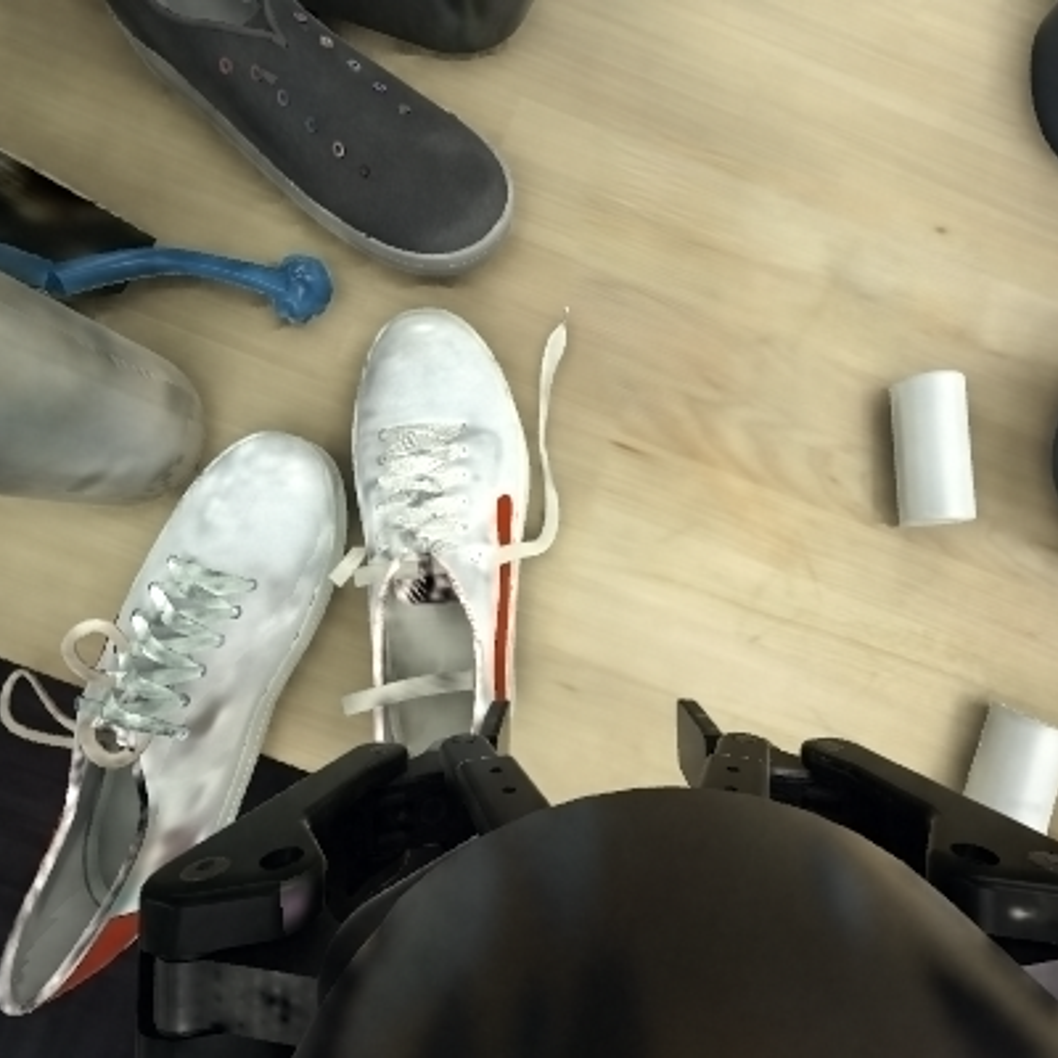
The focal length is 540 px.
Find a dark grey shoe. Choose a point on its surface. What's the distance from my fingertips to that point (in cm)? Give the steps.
Where the fingertips would meet: pixel (595, 731), depth ≈ 17.9 cm
Dark grey shoe: pixel (294, 93), depth ≈ 25.2 cm
Ahead = object depth - fingertip depth = 25.2 - 17.9 = 7.3 cm
Right of the fingertips ≈ -13.6 cm
Down from the fingertips ≈ -27.0 cm
Distance = √(ahead² + right² + down²) = √(7.3² + (-13.6)² + (-27.0)²) = 31.1 cm
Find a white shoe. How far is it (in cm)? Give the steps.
Position in the image: (239, 596)
Opposite edges: (82, 694), (253, 768)
Span in pixels = √((253 - 82)² + (768 - 694)²) = 186 px
Actual span ≈ 8.3 cm
Depth = focal length × actual span / span in pixels = 540 × 8.3 / 186 = 24.1 cm
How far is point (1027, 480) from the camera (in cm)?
31.5
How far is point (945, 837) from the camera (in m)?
0.086
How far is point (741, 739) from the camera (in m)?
0.129
